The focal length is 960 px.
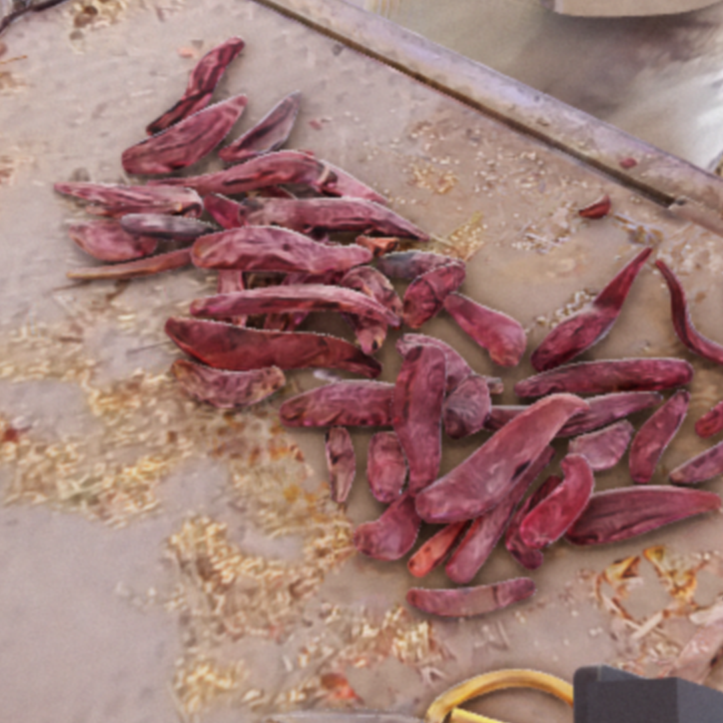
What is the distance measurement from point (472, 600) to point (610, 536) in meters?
0.101

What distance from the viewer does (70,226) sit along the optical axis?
825 mm

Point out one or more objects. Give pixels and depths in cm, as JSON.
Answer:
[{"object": "big chili", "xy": [548, 416], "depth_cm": 68.4}, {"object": "dark red vegetable", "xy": [448, 280], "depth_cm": 76.8}]

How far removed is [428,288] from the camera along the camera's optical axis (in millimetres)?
764

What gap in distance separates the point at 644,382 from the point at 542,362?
0.071 m

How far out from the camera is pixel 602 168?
847mm

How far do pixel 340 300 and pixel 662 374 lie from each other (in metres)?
0.235

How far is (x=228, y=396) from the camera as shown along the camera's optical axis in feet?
2.421

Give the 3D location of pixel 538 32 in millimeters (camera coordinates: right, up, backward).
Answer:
(178, 337, -1076)

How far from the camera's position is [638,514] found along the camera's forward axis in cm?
66.2

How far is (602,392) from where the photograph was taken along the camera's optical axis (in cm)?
72.4

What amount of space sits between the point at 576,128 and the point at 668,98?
0.423m

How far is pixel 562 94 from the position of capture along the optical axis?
119.1 cm

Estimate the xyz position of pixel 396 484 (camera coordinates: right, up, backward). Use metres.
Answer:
(0.024, -0.089, -0.688)

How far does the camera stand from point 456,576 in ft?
2.162
